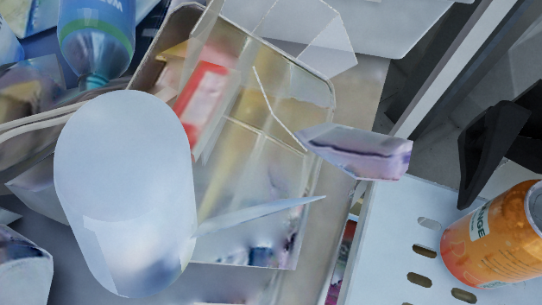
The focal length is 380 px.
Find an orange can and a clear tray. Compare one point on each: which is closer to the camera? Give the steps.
Orange can: pixel (501, 254), depth ≈ 27.5 cm
Clear tray: pixel (246, 4), depth ≈ 34.3 cm
Depths: 27.5 < 34.3
Closer: orange can
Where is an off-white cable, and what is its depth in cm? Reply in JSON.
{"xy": [30, 126], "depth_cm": 30.1}
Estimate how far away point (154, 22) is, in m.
0.49
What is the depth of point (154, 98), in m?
0.24
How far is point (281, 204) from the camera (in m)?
0.29
